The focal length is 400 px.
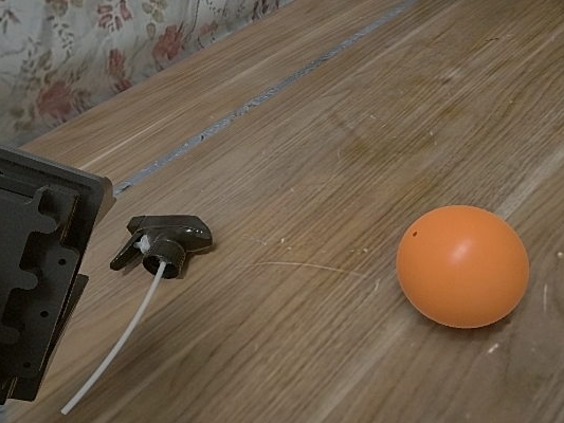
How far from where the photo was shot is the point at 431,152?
389mm

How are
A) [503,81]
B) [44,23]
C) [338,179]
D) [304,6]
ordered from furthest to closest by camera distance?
1. [304,6]
2. [44,23]
3. [503,81]
4. [338,179]

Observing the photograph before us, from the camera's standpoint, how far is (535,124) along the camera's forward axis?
0.38 m

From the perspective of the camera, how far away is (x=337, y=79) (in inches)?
21.28

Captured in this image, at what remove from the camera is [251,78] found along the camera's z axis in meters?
0.60

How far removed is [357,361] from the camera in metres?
0.26

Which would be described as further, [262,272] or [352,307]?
[262,272]

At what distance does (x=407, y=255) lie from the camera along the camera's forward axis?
23.8cm

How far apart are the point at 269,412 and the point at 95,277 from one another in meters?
0.21

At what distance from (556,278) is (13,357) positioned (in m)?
0.31

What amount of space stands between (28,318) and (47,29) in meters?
0.54

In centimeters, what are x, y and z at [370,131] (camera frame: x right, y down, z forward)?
(9.7, -8.7, 43.7)

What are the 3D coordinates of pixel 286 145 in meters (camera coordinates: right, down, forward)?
(0.005, -0.075, 0.456)

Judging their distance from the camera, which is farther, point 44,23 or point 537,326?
point 44,23

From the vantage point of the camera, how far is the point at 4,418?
28.9 centimetres

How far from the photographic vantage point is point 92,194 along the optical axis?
0.486ft

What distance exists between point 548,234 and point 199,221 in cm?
27.8
